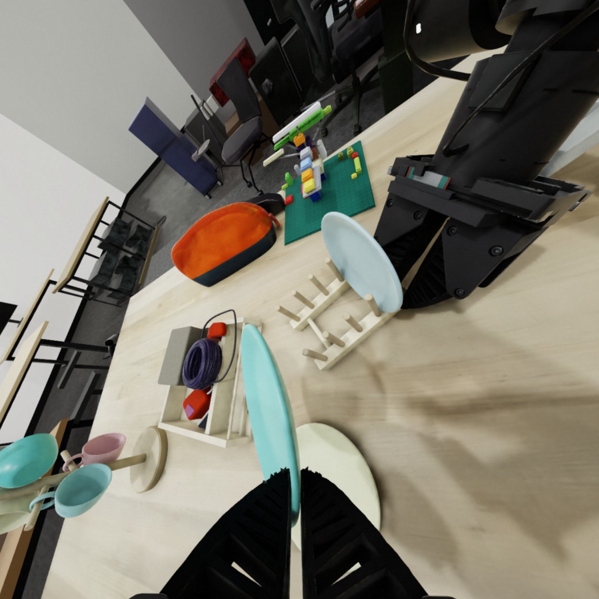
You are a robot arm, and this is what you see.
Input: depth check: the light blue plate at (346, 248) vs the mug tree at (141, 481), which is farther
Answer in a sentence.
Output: In terms of distance to the camera, between the light blue plate at (346, 248) and the mug tree at (141, 481) the larger belongs to the mug tree.
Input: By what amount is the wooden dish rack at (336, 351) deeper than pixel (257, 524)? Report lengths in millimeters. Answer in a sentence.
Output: Measured from the camera, the wooden dish rack at (336, 351) sits behind pixel (257, 524) by 154 mm.
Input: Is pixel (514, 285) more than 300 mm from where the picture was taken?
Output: no
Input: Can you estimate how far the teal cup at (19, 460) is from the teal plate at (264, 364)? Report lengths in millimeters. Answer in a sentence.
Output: In the real scene, the teal plate at (264, 364) and the teal cup at (19, 460) are separated by 358 mm, point to point.
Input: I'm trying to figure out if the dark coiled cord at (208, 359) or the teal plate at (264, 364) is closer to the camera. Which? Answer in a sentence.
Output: Of the dark coiled cord at (208, 359) and the teal plate at (264, 364), the shallower in depth is the teal plate.
